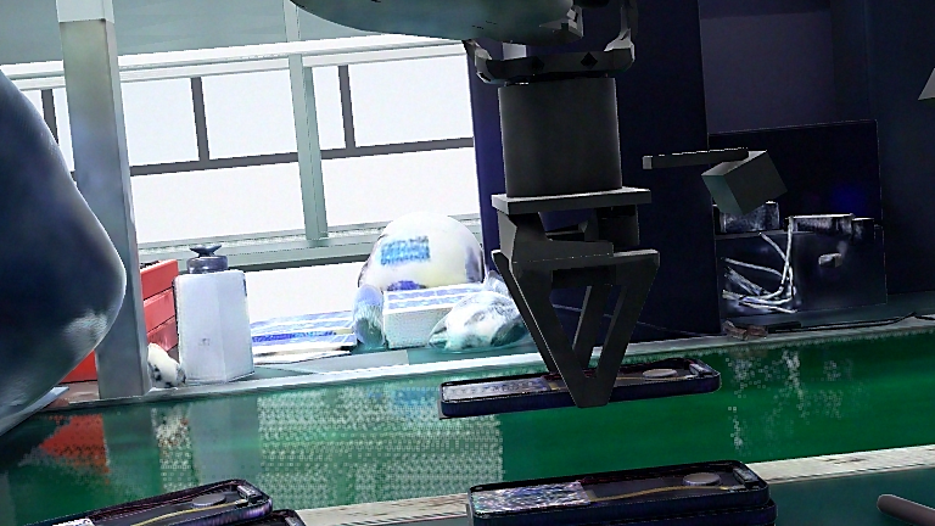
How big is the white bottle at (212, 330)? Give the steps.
Actual size ≈ 10.4 cm
Edge pixels: (207, 272), (218, 383)
Apparent size = √((218 − 207)² + (383 − 272)²) = 112 px
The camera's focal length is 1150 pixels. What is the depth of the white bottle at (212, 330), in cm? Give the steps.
Depth = focal length × actual size ÷ apparent size = 1150 × 10.4 ÷ 112 = 106.8 cm
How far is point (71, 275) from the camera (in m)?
0.903
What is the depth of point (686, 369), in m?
0.597
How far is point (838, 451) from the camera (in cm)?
68.1
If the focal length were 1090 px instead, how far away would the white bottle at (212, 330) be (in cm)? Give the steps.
Depth = focal length × actual size ÷ apparent size = 1090 × 10.4 ÷ 112 = 101.2 cm
